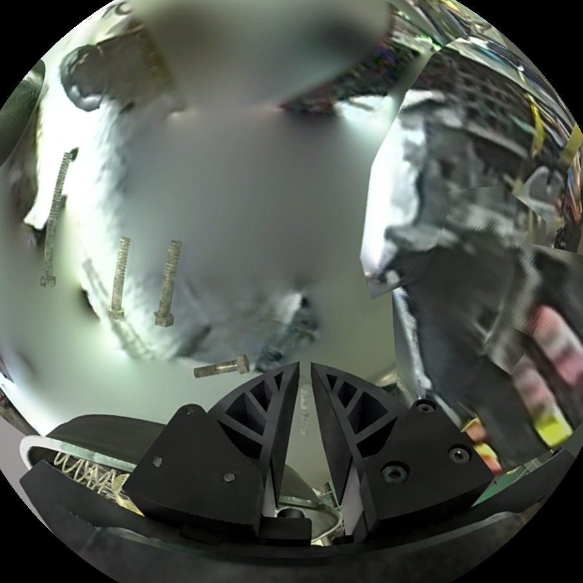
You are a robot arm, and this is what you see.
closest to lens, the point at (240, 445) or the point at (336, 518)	The point at (240, 445).
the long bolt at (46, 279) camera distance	0.07 m.
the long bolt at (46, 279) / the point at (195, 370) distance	0.09 m.
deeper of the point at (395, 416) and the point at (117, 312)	The point at (117, 312).
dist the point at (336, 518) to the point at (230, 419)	0.13 m.
